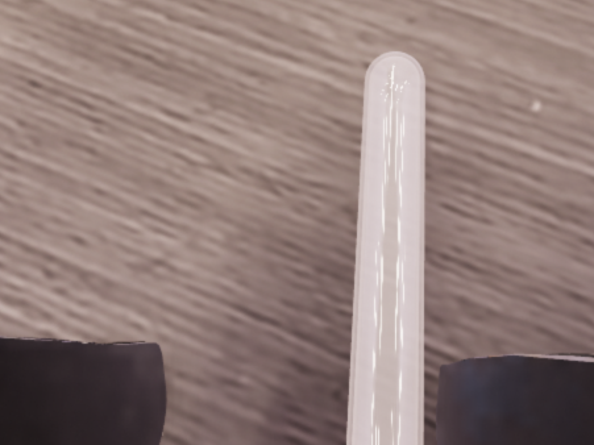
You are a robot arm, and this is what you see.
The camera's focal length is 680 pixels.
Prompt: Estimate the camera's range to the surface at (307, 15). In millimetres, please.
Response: 146 mm

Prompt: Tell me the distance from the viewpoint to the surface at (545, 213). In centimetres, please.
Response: 12.3 cm

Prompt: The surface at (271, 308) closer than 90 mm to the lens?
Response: no

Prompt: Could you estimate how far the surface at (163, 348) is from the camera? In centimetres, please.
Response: 12.1 cm

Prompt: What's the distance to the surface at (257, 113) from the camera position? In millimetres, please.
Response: 137 mm

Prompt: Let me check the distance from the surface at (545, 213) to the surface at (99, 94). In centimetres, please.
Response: 9.1 cm

